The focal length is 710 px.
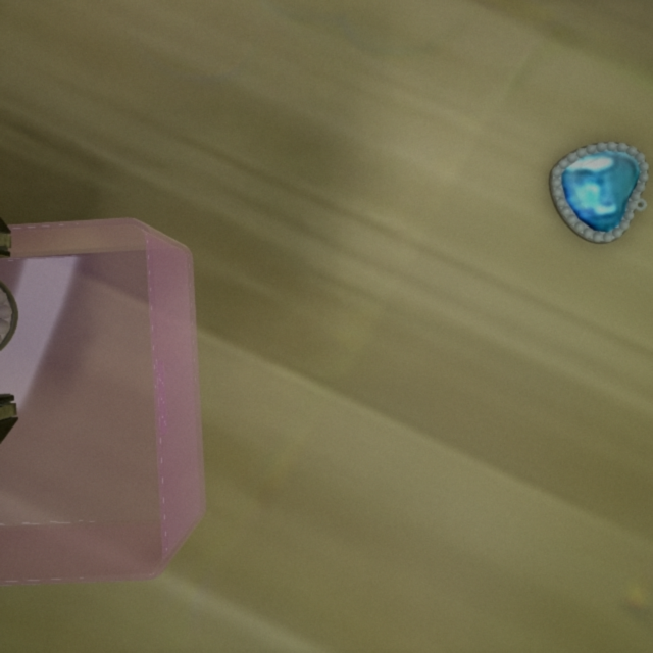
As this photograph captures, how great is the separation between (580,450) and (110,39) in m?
0.213

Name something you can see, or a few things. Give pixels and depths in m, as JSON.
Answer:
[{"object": "blue pendant", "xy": [599, 212], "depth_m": 0.232}]

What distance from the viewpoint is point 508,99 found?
239 mm

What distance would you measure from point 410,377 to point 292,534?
6.7 cm

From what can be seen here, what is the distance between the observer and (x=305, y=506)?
9.58 inches

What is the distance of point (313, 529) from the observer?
0.798ft

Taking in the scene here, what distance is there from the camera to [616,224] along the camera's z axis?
0.234m

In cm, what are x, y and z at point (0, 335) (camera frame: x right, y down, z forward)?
(-7.2, 0.2, 15.9)

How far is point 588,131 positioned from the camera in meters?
0.238

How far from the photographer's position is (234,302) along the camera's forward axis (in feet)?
0.801

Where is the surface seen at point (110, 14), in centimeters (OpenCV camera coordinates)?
(-7.4, -10.7, 24.6)

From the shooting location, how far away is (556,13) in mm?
239

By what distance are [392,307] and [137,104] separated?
11.2 centimetres

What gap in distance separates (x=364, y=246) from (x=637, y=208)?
90 millimetres

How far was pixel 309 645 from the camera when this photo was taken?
0.243 m
